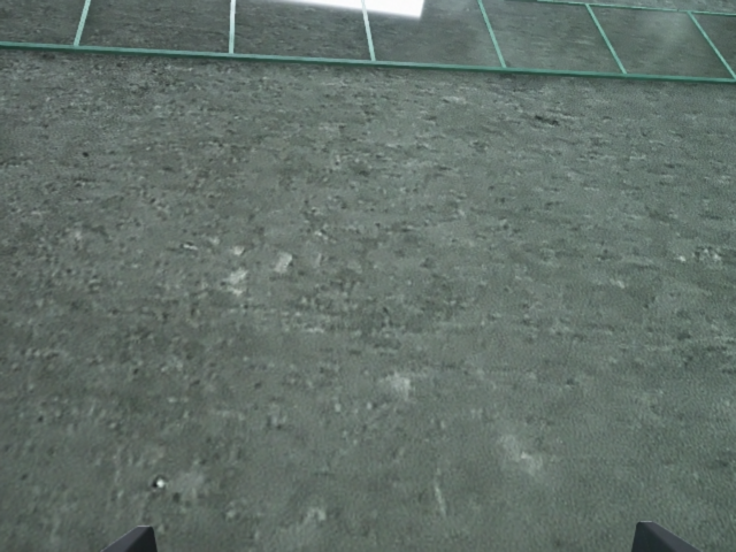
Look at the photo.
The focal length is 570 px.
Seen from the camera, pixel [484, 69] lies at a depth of 42.2cm.
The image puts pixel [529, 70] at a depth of 42.9cm.
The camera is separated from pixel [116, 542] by 9.8cm.
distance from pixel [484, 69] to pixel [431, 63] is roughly 4.0cm
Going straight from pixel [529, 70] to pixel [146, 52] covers 27.5cm.
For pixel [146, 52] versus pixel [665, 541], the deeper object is pixel [146, 52].
